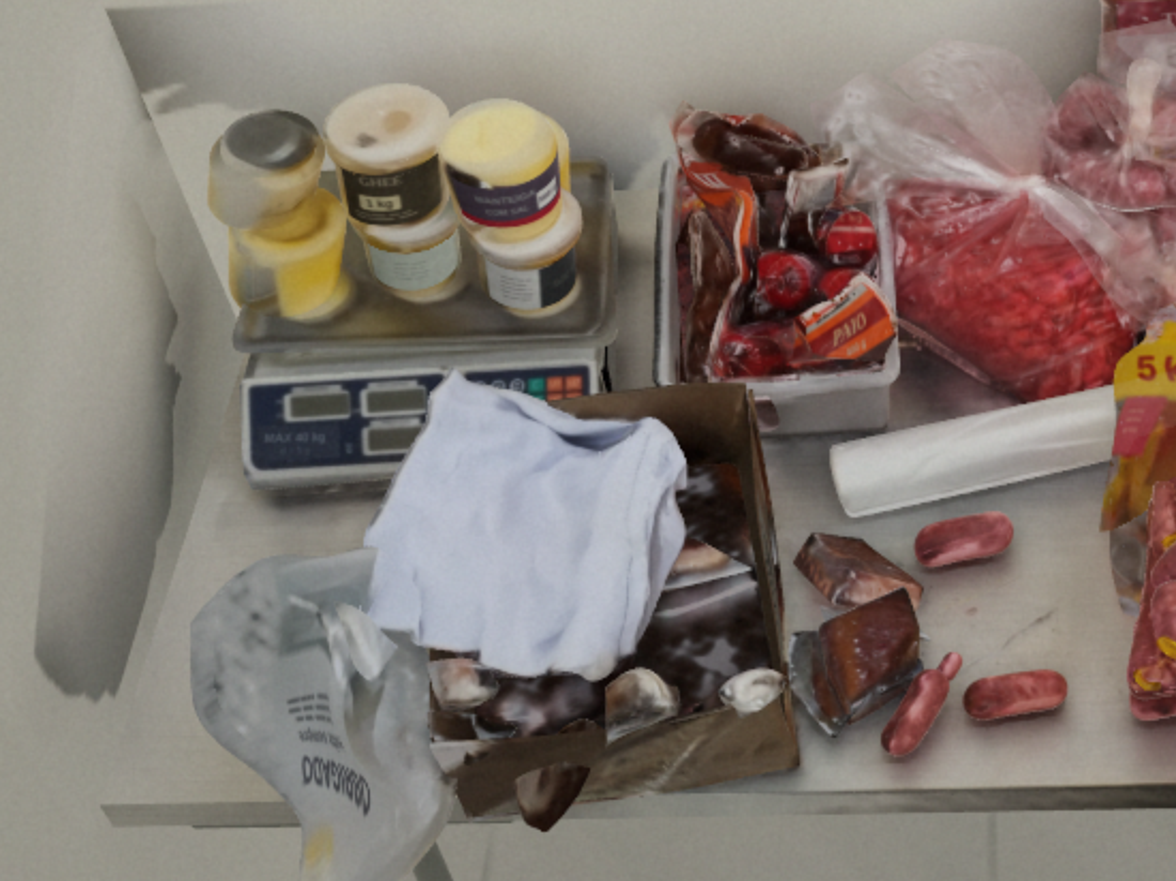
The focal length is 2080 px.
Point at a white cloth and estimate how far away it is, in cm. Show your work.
Pixel: (482, 516)
Edge pixels: (384, 498), (671, 569)
Apparent span = sqrt((671 - 384)^2 + (569 - 498)^2) = 296 px
True span: about 23.5 cm
Depth = focal length * true span / apparent span = 2080 * 23.5 / 296 = 165.1 cm
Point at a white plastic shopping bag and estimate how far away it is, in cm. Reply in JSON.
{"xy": [287, 634], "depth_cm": 153.0}
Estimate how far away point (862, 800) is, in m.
1.67
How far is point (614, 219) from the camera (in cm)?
210.1
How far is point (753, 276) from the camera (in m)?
1.90
